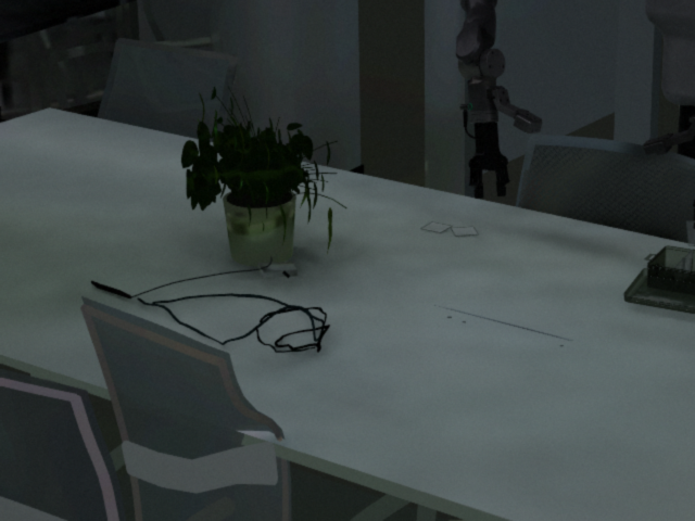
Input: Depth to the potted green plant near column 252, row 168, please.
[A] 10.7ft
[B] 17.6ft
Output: [A] 10.7ft
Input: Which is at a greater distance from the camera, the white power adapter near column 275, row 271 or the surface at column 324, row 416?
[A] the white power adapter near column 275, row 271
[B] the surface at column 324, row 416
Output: [A] the white power adapter near column 275, row 271
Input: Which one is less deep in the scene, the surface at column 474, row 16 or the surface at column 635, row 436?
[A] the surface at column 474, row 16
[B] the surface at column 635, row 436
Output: [B] the surface at column 635, row 436
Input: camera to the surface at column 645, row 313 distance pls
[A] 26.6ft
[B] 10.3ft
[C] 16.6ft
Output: [B] 10.3ft
